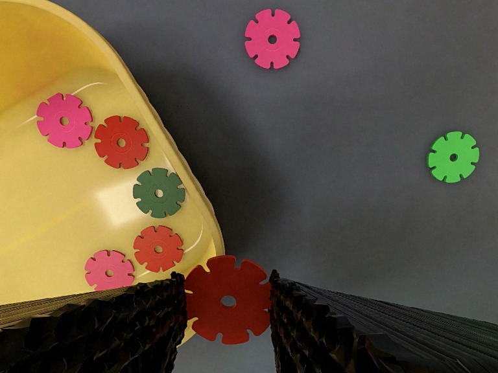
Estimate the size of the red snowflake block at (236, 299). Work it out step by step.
True size ~ 2.9 cm
Edge pixels: (185, 299), (269, 299)
Size in the image = 269 - 185 = 84 px
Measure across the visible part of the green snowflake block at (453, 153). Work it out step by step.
True size ~ 3.3 cm
Edge pixels: (445, 181), (460, 132)
Size in the image = sqrt((460 - 445)**2 + (181 - 132)**2) = 51 px
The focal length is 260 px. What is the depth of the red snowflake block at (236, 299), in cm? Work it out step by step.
Depth = focal length * true size / size in the image = 260 * 2.9 / 84 = 9.0 cm
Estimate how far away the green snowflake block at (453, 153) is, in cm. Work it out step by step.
Depth = focal length * true size / size in the image = 260 * 3.3 / 51 = 16.8 cm
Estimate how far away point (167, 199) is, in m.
0.168
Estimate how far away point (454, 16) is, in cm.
15.7
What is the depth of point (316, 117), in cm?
16.6
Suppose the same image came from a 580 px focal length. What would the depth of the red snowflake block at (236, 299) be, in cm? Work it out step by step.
Depth = focal length * true size / size in the image = 580 * 2.9 / 84 = 20.0 cm
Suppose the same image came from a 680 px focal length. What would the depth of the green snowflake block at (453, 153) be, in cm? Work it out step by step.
Depth = focal length * true size / size in the image = 680 * 3.3 / 51 = 44.0 cm
